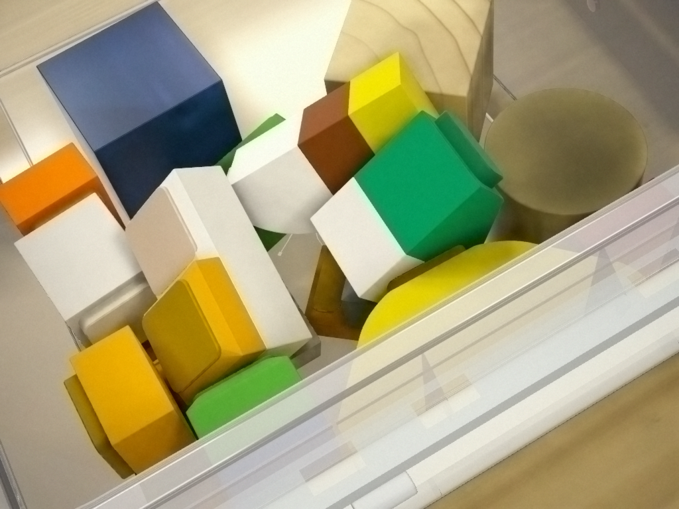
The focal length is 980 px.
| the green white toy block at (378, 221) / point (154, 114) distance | 104 millimeters. |
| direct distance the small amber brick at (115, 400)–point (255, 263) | 59 millimeters. |
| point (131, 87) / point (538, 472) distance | 194 millimeters. |
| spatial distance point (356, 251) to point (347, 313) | 45 millimeters. |
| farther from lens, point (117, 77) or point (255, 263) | Point (117, 77). |
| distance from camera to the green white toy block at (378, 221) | 287 millimeters. |
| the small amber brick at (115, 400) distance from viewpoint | 273 millimeters. |
